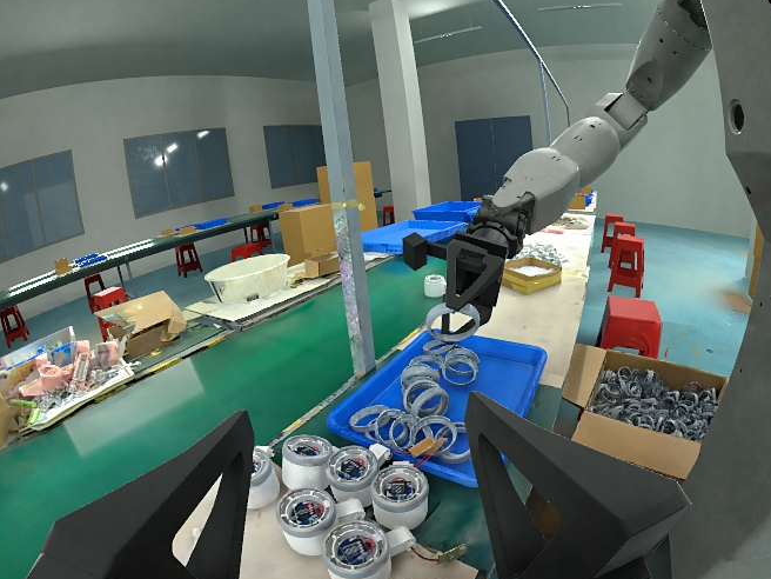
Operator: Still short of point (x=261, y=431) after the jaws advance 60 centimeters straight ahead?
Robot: no
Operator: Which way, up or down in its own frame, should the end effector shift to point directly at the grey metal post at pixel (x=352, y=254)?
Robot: down
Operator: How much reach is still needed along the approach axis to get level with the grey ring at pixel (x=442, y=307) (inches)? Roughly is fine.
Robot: about 9 inches
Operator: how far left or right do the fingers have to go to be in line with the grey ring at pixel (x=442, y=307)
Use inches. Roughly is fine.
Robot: 4 inches to the right
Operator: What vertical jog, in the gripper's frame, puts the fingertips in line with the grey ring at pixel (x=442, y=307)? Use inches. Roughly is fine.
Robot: 3 inches down
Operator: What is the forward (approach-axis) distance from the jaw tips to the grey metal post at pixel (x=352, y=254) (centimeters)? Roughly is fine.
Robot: about 42 centimeters
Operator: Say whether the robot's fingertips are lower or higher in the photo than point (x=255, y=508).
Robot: higher
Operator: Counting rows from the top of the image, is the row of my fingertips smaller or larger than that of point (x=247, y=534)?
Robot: smaller
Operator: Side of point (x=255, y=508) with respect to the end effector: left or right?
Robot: left
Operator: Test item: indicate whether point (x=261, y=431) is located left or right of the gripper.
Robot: left
